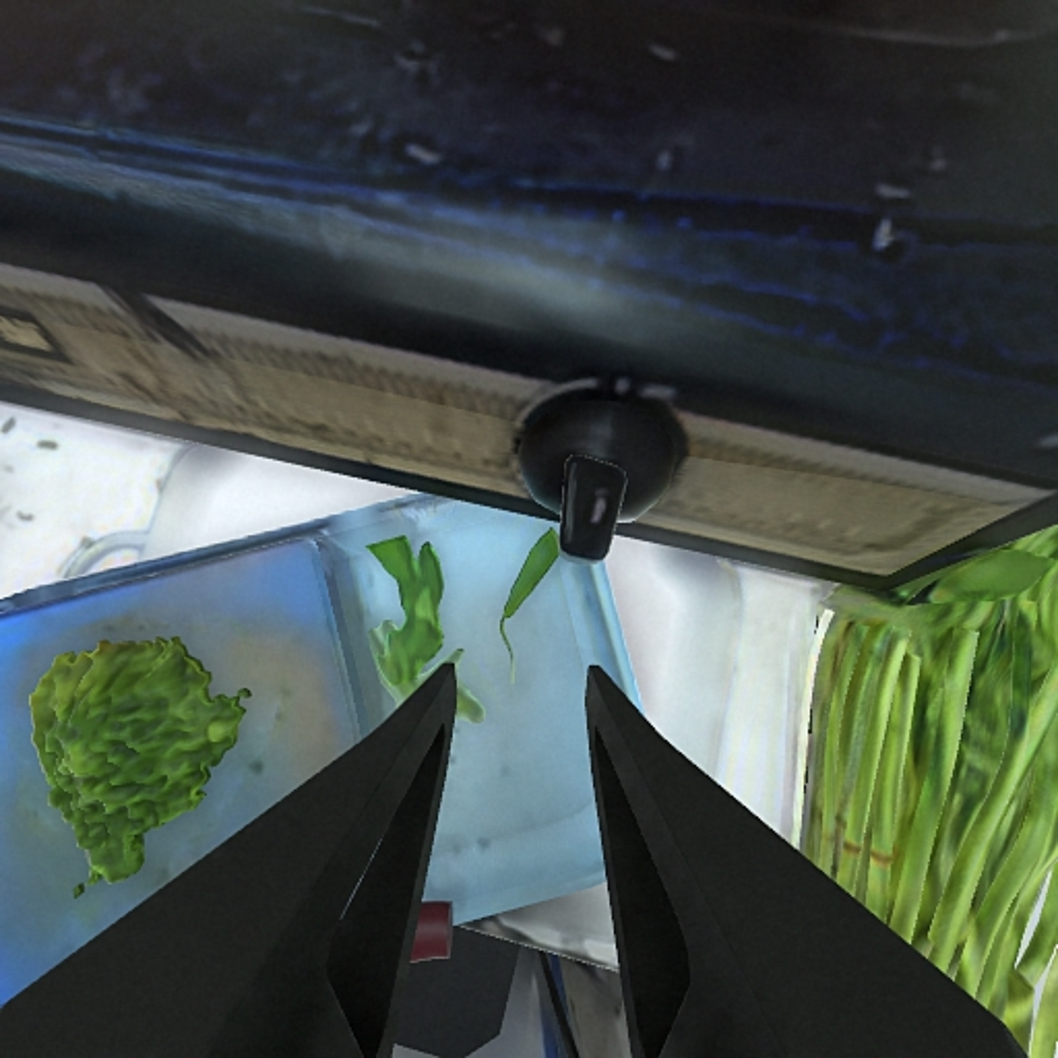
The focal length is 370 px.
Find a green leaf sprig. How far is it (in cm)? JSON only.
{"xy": [418, 610], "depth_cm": 18.3}
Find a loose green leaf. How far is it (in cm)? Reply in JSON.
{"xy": [530, 569], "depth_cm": 18.3}
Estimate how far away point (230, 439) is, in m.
0.155
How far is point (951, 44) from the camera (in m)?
0.089
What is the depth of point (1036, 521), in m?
0.111
